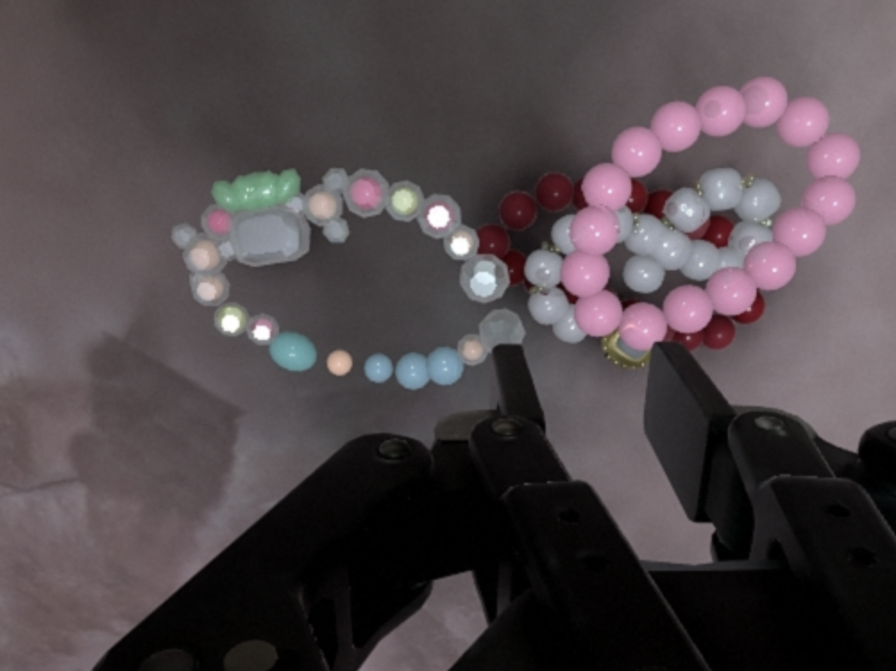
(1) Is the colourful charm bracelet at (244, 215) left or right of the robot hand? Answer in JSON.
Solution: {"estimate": "left"}
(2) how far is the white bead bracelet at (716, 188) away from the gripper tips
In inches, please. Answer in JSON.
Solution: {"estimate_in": 2.5}
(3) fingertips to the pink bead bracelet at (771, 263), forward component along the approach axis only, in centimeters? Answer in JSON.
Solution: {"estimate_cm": 2.9}
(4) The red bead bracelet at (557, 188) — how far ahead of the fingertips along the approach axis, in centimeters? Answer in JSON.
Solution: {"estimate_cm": 4.8}
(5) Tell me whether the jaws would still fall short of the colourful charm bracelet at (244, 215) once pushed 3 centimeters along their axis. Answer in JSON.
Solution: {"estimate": true}
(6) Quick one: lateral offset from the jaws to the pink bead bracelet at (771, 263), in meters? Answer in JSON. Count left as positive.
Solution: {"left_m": -0.050}
